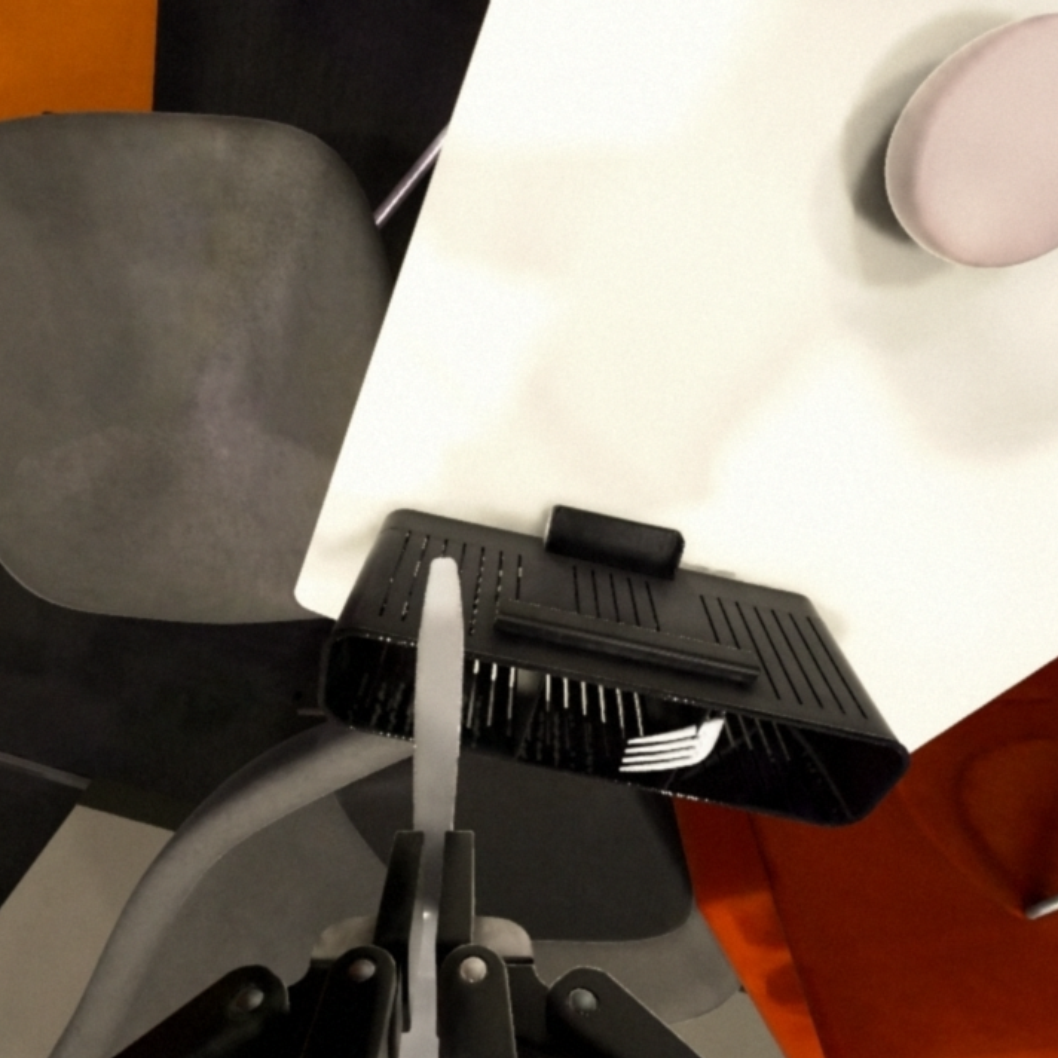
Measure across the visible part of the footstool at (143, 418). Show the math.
True size ≈ 49.9 cm
Edges: (136, 616), (154, 111)
Size in pixels = √((154 - 136)² + (616 - 111)²) = 505 px
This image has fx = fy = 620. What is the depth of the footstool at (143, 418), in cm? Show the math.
Depth = focal length × true size / size in pixels = 620 × 49.9 / 505 = 61.3 cm
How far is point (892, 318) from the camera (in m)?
0.280
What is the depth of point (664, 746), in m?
0.269
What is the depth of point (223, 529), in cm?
67.0
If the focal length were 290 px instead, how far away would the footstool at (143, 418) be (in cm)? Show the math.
Depth = focal length × true size / size in pixels = 290 × 49.9 / 505 = 28.7 cm
